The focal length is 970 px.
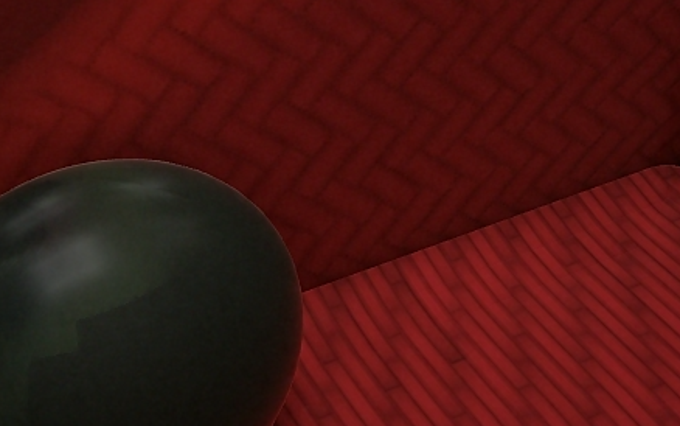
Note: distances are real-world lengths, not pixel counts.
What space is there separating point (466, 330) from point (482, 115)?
50mm

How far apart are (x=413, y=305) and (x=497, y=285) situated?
0.072ft

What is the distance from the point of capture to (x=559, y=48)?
0.230 meters

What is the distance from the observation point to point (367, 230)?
0.758 ft

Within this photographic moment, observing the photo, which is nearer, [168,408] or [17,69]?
[168,408]

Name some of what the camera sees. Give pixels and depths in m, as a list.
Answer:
- dark ovoid (106,352): 0.137 m

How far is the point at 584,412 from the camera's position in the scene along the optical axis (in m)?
0.213

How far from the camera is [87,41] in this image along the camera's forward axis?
0.569 feet

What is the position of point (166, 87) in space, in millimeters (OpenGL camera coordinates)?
(-33, 24, -186)

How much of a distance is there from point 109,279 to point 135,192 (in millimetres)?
15

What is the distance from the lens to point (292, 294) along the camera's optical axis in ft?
0.542

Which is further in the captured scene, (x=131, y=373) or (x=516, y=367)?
(x=516, y=367)

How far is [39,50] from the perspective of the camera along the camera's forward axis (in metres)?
0.170

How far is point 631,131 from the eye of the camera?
0.258m

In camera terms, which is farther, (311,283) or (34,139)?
(311,283)

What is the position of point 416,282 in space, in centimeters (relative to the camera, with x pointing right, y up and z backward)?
(1.8, -1.7, -23.8)

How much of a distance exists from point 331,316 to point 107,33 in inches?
3.47

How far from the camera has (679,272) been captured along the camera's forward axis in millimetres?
246
